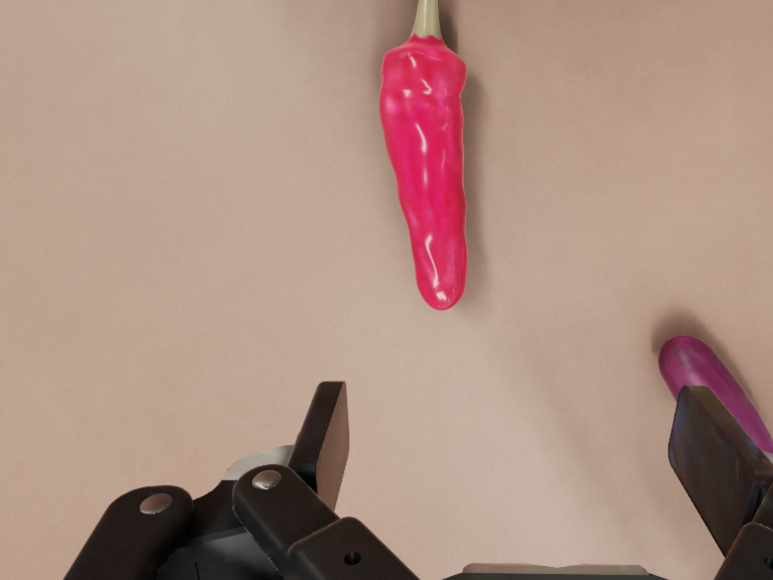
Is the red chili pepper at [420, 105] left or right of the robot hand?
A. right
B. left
B.
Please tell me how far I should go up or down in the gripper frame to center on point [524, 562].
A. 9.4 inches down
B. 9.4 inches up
A.
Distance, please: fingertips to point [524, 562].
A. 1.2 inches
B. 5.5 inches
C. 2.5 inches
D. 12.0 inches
D.
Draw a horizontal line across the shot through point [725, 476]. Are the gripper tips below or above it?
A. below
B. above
B.
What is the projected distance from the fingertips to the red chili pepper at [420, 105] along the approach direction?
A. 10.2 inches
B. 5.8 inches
B.
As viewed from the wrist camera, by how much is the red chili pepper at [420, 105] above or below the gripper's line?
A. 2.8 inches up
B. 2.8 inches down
A.
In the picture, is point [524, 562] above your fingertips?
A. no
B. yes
A.
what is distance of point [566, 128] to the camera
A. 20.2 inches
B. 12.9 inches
B.
